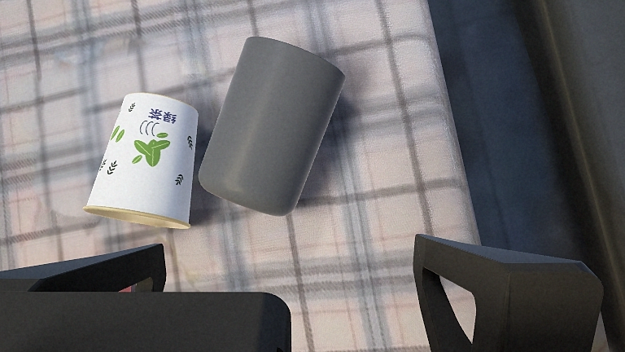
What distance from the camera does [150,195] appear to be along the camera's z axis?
331mm

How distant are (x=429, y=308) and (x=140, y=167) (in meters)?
0.232

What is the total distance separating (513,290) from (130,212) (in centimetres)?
26.8

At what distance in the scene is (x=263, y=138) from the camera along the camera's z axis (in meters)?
0.312

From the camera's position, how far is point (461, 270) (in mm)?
131

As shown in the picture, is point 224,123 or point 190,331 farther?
point 224,123

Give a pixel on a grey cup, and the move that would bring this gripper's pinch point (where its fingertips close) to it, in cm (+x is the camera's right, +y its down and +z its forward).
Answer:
[299,92], offset (0.0, -8.0, 13.2)

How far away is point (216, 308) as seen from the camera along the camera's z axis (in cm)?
9.8

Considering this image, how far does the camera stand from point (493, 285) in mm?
111

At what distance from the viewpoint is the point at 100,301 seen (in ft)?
0.328

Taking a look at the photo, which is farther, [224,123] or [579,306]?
[224,123]

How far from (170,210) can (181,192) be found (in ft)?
0.052

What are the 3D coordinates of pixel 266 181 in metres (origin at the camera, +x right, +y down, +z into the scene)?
(-0.028, 0.003, 0.314)

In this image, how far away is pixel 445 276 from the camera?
0.473 ft

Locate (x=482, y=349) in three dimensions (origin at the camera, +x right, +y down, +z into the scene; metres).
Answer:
(0.039, 0.040, 0.118)

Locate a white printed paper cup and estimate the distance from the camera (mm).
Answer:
[150, 142], 339 mm

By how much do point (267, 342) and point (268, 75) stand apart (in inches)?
9.60

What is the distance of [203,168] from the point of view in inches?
12.95

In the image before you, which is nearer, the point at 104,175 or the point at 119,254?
the point at 119,254
